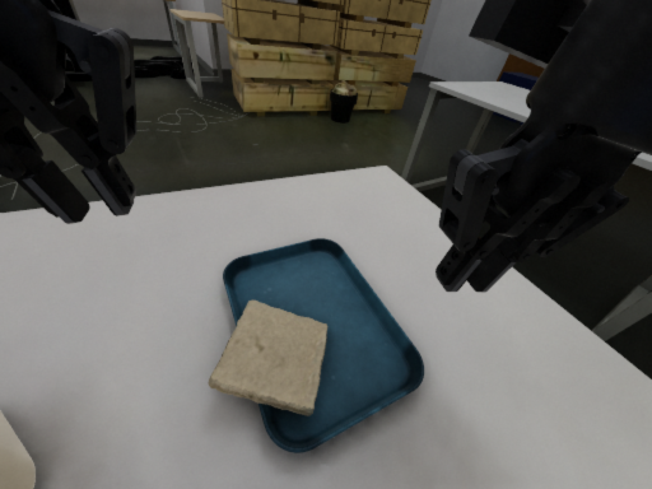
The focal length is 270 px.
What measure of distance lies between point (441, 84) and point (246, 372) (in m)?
1.80

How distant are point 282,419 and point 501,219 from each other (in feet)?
0.79

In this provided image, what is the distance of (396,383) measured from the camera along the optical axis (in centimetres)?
28.0

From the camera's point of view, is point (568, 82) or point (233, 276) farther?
point (233, 276)

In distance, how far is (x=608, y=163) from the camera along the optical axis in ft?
0.49

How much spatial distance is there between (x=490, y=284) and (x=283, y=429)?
215 mm

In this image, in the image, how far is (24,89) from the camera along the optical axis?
12.8cm

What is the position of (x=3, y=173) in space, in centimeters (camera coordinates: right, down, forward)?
(-18.5, -4.0, 15.5)

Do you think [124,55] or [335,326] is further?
[335,326]

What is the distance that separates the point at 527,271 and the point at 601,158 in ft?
5.88

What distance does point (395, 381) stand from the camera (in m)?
0.28

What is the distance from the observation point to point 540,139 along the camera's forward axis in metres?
0.13

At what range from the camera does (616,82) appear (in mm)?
112

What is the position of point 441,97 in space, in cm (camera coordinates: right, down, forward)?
(68.2, -87.0, 159.9)

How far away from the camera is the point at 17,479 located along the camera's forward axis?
17.2cm

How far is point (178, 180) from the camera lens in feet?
6.15

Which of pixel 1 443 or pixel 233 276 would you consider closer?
pixel 1 443

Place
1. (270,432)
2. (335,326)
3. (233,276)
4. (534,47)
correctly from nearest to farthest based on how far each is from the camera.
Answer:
1. (534,47)
2. (270,432)
3. (335,326)
4. (233,276)

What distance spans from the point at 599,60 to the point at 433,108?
69.37 inches

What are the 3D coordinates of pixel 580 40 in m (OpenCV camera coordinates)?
(0.116, -0.093, 0.123)

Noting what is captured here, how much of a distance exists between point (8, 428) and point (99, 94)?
25.1 centimetres

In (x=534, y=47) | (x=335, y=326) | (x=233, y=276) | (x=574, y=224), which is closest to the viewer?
(x=534, y=47)

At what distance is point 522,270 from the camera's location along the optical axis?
1.60 metres
